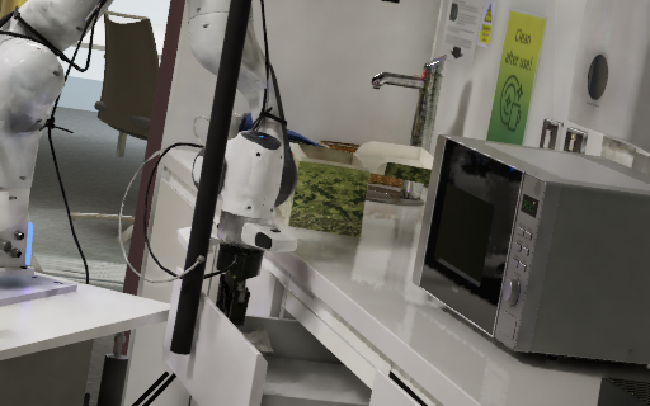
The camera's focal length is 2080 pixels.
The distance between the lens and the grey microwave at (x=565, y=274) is 2.9 meters.
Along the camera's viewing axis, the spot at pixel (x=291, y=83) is 4.6 meters out.
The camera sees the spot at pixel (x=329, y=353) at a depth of 3.6 meters.
